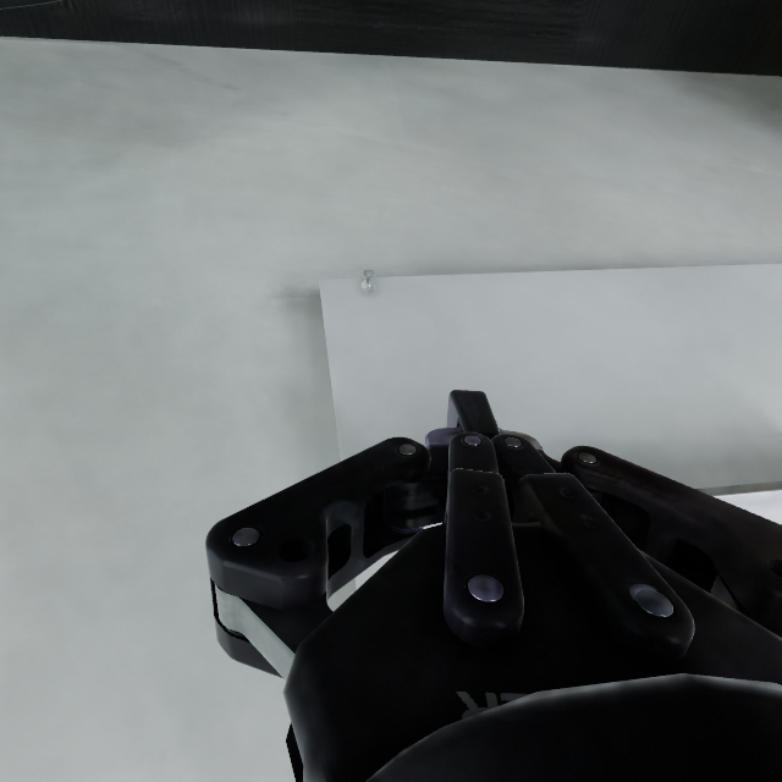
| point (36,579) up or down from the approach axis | Down. |
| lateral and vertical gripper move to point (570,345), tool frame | Right 11.6 cm / down 3.5 cm. |
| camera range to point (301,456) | 32.5 cm. |
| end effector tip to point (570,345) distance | 24.0 cm. |
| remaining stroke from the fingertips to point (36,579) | 4.4 cm. |
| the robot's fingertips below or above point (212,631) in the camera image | Above. |
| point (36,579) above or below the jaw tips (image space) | Below. |
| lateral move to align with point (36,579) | Left 23.0 cm. |
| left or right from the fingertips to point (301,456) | Left. |
